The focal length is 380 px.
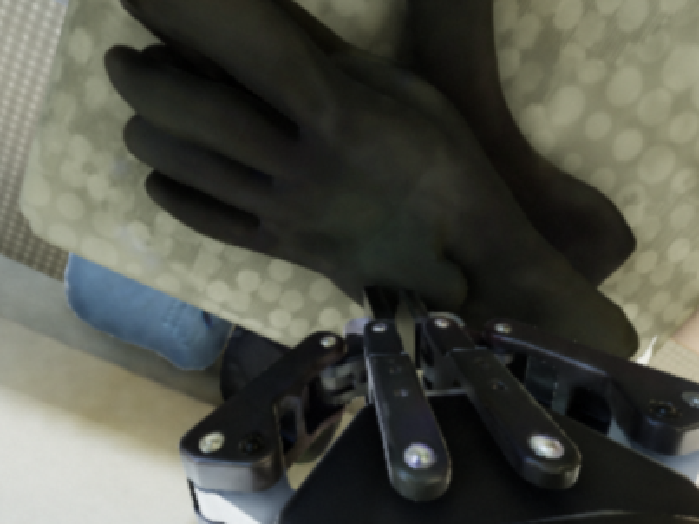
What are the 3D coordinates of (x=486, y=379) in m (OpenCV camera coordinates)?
(0.033, 0.029, 0.094)

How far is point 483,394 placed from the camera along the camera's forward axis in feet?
0.292

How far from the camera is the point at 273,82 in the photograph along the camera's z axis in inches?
5.05

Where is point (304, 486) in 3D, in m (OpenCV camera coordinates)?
(-0.009, 0.046, 0.075)

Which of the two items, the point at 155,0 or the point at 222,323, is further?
the point at 222,323

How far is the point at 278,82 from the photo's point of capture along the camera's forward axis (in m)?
0.128

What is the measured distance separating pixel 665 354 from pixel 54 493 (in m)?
1.492

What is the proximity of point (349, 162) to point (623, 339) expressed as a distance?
0.134m

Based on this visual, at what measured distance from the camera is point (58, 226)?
0.670 ft

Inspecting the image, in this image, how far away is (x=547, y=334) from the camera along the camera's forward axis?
0.395 ft

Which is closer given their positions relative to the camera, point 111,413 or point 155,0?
point 155,0

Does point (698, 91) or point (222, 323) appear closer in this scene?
point (698, 91)

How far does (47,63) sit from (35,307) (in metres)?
0.512

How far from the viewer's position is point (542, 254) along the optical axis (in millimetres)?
150

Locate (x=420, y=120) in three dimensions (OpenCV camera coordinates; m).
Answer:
(0.025, -0.051, 0.141)

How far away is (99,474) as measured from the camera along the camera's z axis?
54.9cm

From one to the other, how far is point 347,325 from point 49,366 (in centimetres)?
67.7

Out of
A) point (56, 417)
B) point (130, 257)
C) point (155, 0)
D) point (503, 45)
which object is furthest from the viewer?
point (56, 417)

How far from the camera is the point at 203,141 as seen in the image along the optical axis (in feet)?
0.445

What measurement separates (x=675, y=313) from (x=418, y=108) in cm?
22.3

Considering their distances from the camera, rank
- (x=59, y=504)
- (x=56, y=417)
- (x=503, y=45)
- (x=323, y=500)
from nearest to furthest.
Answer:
(x=323, y=500) → (x=503, y=45) → (x=56, y=417) → (x=59, y=504)

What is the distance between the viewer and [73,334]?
0.725 m

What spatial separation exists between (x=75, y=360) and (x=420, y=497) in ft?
2.461
